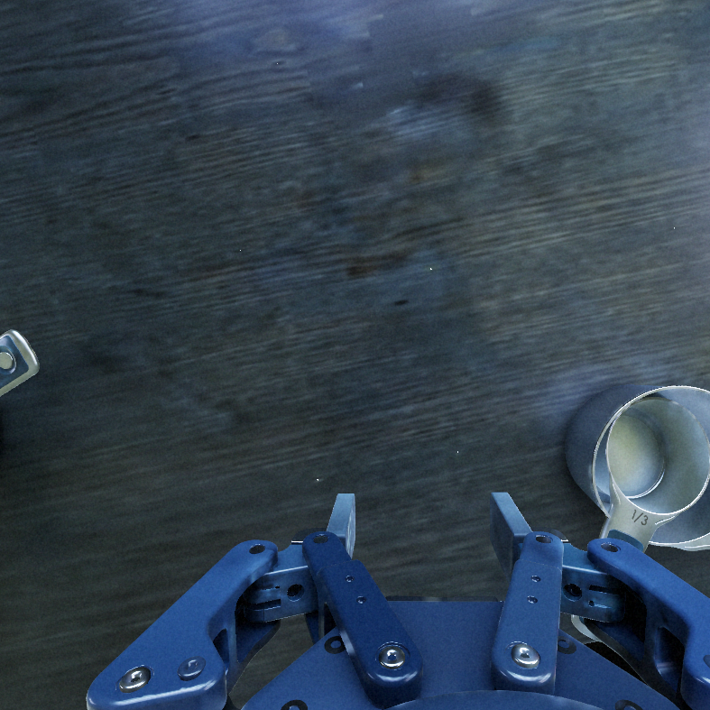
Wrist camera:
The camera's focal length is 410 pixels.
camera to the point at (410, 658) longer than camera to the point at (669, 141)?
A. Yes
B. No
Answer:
B
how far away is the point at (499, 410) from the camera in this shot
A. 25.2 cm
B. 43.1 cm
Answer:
A
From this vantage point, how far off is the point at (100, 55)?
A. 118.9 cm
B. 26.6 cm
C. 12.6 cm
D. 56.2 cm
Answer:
B
